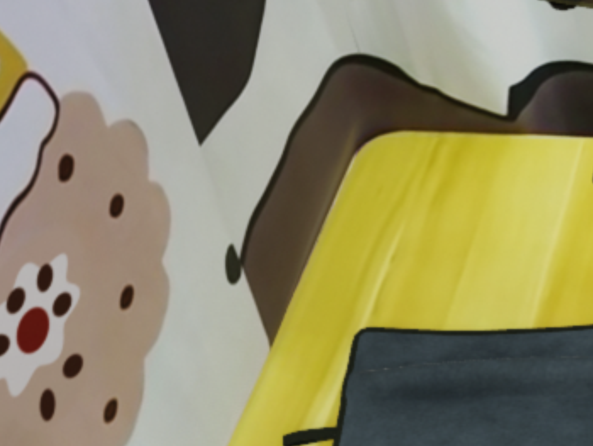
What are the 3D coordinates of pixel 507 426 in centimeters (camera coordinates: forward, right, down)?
(78.7, 14.9, 14.4)

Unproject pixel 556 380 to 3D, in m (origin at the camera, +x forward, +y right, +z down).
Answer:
(0.789, 0.185, 0.112)

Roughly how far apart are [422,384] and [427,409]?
19mm

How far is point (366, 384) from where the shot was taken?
84.1 centimetres

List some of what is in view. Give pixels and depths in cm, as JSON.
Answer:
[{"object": "dark grey cloth", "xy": [539, 423], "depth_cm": 78.1}]

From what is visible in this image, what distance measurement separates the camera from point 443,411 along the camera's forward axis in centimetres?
81.3

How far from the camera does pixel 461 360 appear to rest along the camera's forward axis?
0.841 meters

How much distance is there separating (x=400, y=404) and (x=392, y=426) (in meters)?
0.020

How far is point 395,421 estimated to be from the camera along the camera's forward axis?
0.818 metres

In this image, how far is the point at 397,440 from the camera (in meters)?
0.806

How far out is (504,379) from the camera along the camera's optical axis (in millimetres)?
800

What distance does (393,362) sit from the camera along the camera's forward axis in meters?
0.859

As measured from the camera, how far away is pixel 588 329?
828 millimetres
